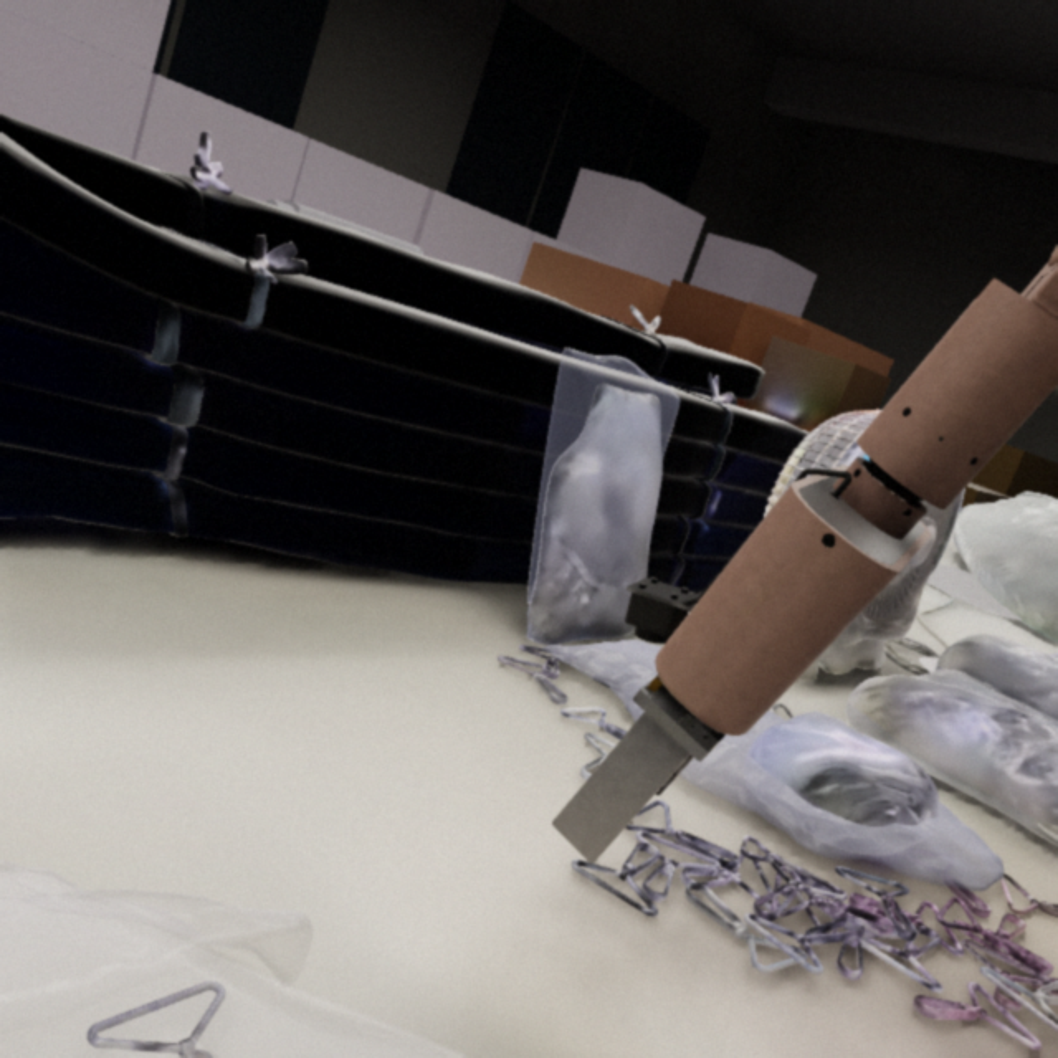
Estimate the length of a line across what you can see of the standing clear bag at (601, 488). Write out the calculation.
Real span ≈ 25.0 cm
Endpoints: (576, 641), (624, 357)
Span in the image = sqrt((624 - 576)^2 + (641 - 357)^2) = 288 px
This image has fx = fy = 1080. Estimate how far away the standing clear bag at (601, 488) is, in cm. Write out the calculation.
Distance from the camera = focal length * real span / span in the image = 1080 * 25.0 / 288 = 93.8 cm
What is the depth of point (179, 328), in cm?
70.2
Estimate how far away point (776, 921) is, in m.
0.562
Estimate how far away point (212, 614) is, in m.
0.697
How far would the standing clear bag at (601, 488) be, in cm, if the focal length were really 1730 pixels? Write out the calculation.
Distance from the camera = focal length * real span / span in the image = 1730 * 25.0 / 288 = 150.2 cm
